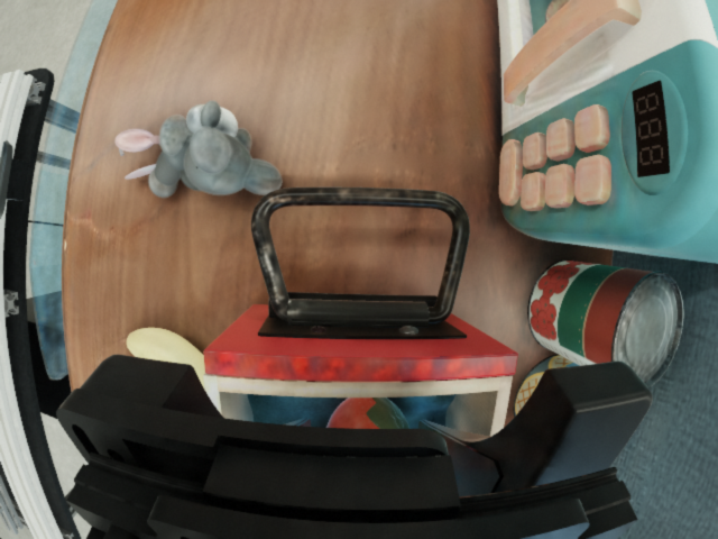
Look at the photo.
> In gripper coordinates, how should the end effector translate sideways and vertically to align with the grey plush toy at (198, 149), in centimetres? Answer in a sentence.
Move the gripper 7.7 cm left and 12.1 cm up.
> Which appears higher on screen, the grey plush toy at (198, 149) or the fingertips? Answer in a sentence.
In the image, the grey plush toy at (198, 149) appears higher than the fingertips.
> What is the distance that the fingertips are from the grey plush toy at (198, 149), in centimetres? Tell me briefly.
roughly 15.0 cm
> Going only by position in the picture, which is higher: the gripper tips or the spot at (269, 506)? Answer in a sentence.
In the picture, the gripper tips appear higher than the spot at (269, 506).
